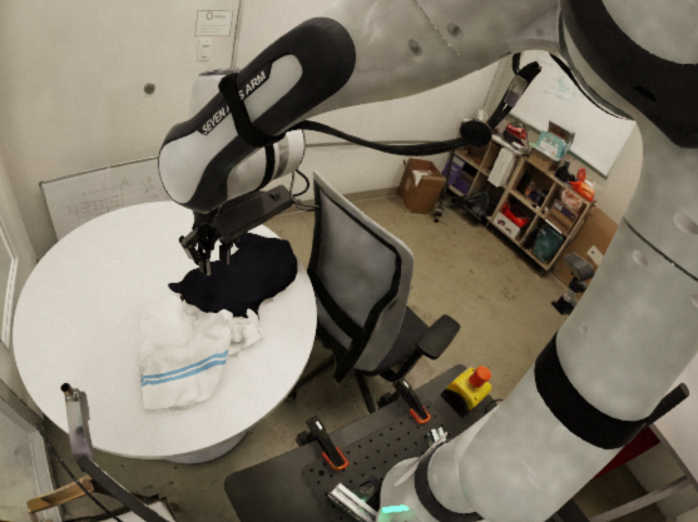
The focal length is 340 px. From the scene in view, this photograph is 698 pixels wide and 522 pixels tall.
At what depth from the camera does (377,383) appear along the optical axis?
63.25 inches

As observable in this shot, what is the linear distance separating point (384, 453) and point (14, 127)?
6.399ft

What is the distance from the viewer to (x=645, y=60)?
86mm

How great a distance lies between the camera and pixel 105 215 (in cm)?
98.5

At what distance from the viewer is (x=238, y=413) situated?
66.7cm

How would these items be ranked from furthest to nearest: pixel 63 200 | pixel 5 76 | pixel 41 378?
pixel 63 200, pixel 5 76, pixel 41 378

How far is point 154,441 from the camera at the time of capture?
0.559 m

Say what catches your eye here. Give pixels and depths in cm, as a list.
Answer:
- white towel (169, 348): 69.1 cm
- black cloth (234, 282): 83.7 cm
- emergency stop box (465, 403): 65.9 cm

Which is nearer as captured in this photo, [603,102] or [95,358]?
[603,102]

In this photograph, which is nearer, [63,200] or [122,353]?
[122,353]

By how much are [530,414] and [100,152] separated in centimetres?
193.5

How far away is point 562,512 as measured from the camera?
51.6 centimetres

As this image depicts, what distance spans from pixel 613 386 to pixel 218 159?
34.9cm

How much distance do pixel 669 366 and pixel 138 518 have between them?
106.6cm

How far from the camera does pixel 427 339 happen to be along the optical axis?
3.764ft

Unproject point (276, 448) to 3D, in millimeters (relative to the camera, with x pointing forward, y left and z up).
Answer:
(1247, 292, -772)

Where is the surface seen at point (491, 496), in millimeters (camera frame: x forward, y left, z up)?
(193, -104, -169)

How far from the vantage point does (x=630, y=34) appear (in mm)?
84
